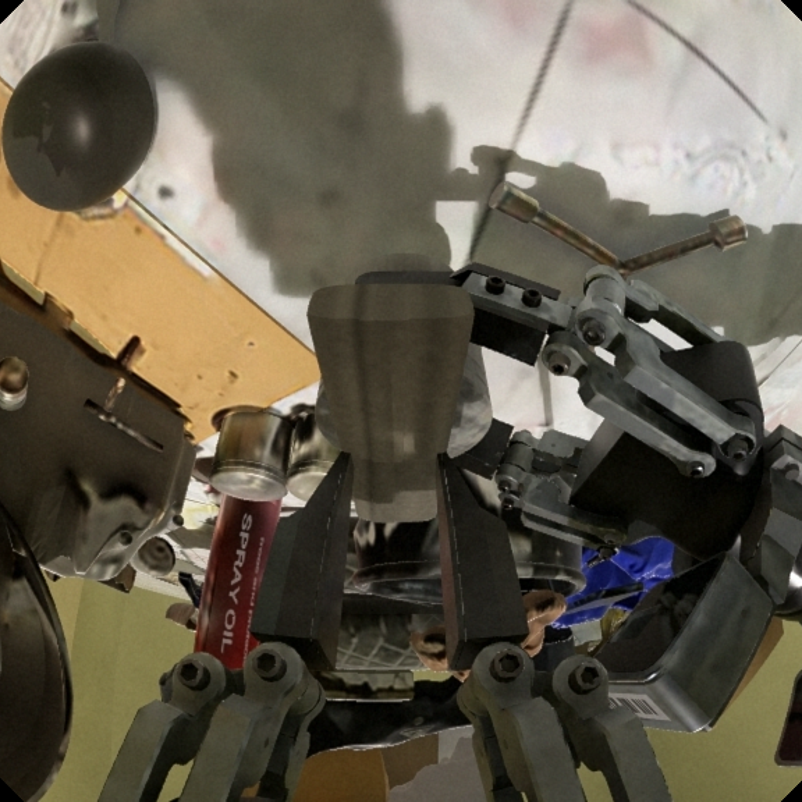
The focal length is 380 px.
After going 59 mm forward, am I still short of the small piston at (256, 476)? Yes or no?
yes
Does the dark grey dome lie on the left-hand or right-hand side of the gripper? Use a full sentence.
The side of the gripper that the dark grey dome is on is the left.
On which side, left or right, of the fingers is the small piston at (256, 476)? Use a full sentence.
To center on the small piston at (256, 476), the arm must translate left.
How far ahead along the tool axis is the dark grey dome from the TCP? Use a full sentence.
To be level with the dark grey dome, the gripper must still advance 33 mm.
